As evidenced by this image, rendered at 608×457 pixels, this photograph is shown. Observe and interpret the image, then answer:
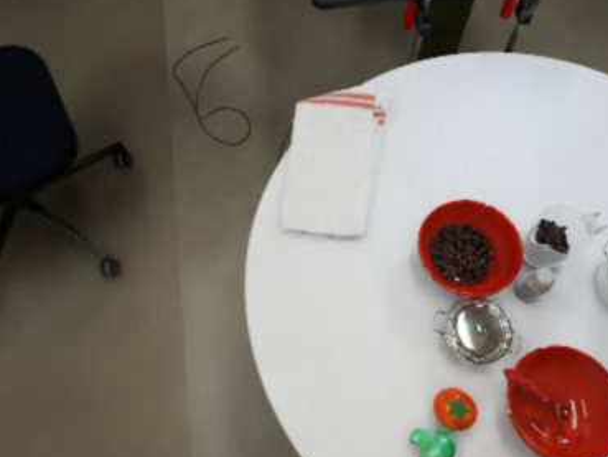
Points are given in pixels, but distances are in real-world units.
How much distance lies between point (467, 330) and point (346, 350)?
0.183m

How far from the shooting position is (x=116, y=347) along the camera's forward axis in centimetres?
148.6

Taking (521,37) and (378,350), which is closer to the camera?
(378,350)

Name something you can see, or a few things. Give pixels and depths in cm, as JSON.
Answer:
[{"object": "red bowl", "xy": [542, 431], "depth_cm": 66.8}, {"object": "beans", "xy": [475, 271], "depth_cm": 76.9}, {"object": "domed steel lid", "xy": [475, 325], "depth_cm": 69.3}, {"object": "white towel", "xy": [313, 179], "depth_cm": 84.1}, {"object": "grey container", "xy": [533, 292], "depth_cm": 71.5}]

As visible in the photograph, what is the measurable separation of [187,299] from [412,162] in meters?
0.951

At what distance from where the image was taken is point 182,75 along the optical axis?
1.895 m

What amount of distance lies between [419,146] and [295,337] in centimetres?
41.2

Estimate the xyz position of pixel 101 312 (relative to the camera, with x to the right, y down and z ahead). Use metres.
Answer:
(-0.648, 0.271, 1.532)

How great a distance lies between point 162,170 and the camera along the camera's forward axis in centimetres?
173.0

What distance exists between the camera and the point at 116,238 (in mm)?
1633

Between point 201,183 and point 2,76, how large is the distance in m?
0.638

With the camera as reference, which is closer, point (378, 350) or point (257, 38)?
point (378, 350)

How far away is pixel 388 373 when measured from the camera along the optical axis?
717 millimetres

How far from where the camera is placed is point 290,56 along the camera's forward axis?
6.262ft

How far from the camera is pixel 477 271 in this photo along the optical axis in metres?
0.764

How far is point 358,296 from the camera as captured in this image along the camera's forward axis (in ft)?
2.516

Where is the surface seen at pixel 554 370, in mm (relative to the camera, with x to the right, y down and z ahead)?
(375, 212, 695)

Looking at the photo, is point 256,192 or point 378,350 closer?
point 378,350
